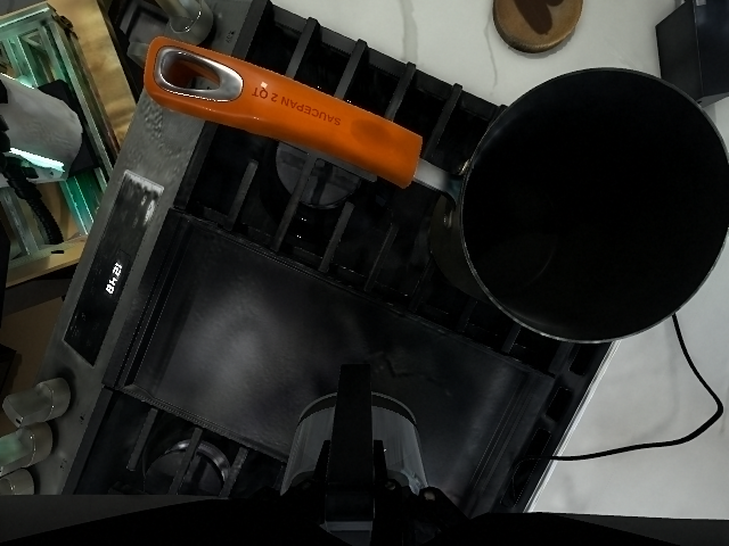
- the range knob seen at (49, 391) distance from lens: 27.9 cm
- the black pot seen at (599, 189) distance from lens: 19.6 cm
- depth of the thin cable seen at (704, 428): 21.4 cm
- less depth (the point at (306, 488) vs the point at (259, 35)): the point at (306, 488)
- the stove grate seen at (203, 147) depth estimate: 24.8 cm
